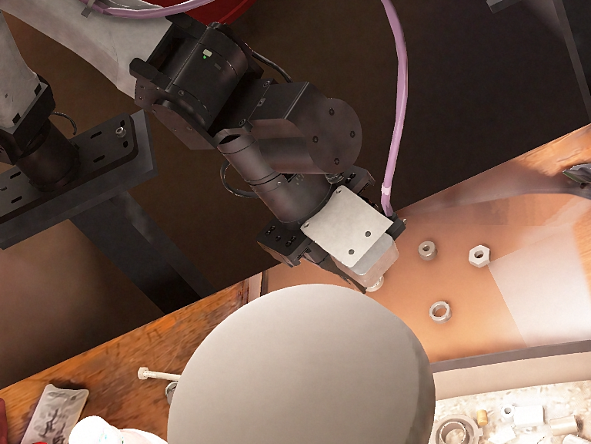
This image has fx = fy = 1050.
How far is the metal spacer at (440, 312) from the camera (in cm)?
90.7
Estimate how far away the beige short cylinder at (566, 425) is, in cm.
84.8
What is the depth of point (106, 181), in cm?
120.3
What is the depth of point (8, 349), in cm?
224.1
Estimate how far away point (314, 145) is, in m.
0.772
